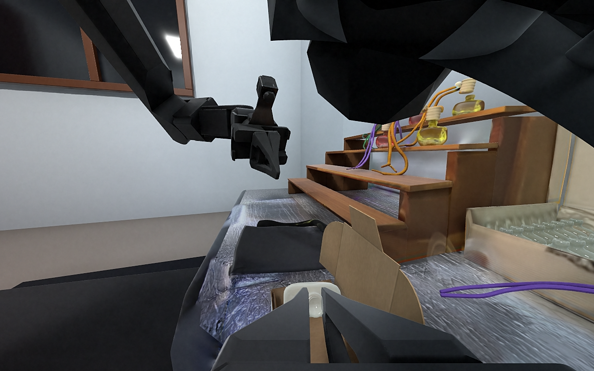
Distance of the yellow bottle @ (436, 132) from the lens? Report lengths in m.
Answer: 0.292 metres
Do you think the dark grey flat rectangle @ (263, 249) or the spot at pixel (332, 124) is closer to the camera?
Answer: the dark grey flat rectangle @ (263, 249)
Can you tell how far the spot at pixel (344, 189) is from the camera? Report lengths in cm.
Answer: 71.1 centimetres
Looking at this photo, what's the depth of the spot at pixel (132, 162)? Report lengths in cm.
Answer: 137.3 centimetres
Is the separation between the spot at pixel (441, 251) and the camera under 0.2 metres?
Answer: no
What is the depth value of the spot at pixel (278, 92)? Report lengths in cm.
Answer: 157.9 centimetres
